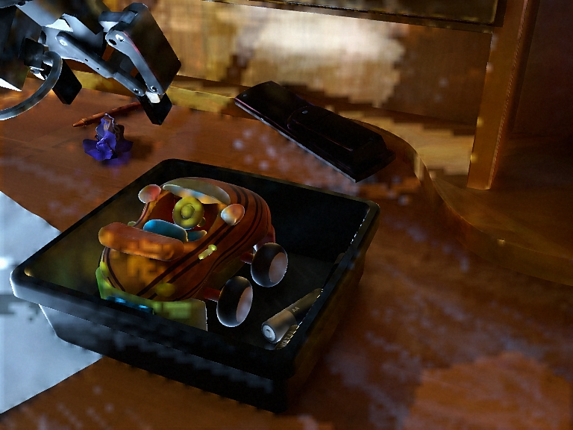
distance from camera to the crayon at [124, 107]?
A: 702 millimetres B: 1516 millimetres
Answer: A
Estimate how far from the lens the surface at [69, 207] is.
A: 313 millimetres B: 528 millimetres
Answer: B
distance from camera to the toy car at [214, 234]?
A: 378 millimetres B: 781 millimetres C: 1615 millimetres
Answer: A
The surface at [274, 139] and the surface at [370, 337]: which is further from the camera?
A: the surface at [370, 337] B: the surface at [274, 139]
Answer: B
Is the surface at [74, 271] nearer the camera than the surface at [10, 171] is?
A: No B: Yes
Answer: B
